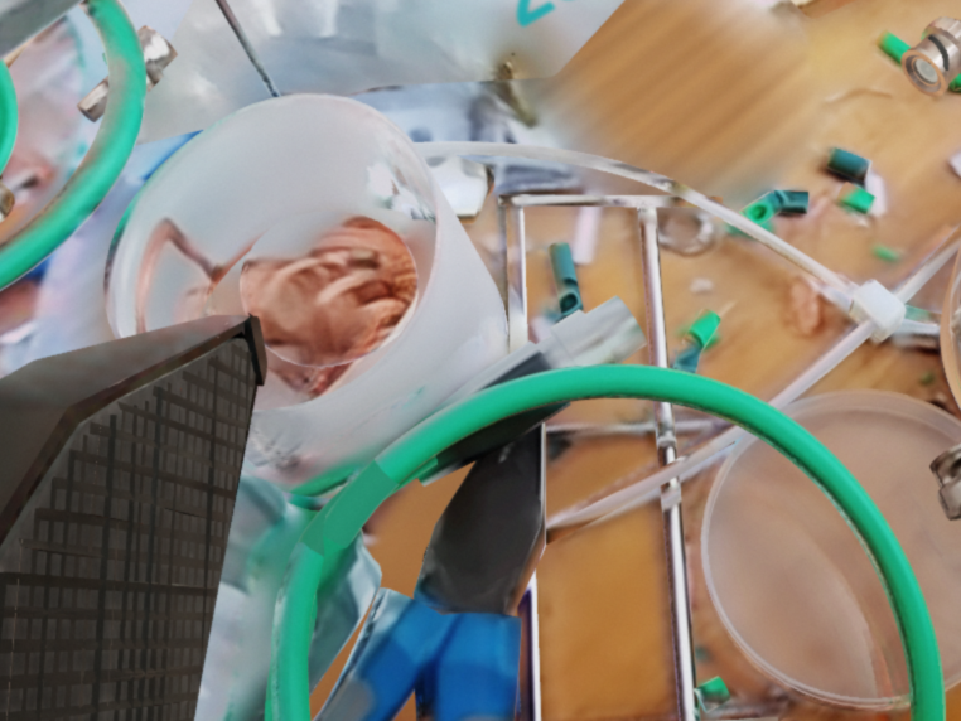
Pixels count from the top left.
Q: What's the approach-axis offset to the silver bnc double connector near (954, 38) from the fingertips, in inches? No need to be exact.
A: 10 in
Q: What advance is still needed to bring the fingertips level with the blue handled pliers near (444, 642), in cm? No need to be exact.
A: 11 cm
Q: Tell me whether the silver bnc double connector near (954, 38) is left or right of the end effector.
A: Right
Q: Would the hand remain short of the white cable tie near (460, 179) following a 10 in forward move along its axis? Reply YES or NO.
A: NO
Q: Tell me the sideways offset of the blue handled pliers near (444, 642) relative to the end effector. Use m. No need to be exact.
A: 0.06 m to the left
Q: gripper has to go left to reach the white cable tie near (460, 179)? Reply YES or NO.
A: YES
